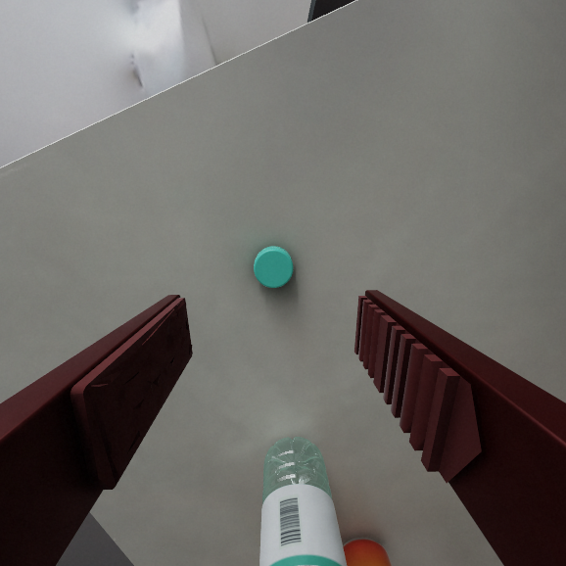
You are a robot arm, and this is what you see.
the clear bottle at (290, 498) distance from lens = 19.1 centimetres
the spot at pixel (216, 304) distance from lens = 21.3 centimetres
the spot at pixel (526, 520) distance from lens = 2.9 centimetres
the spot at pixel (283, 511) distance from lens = 18.4 centimetres
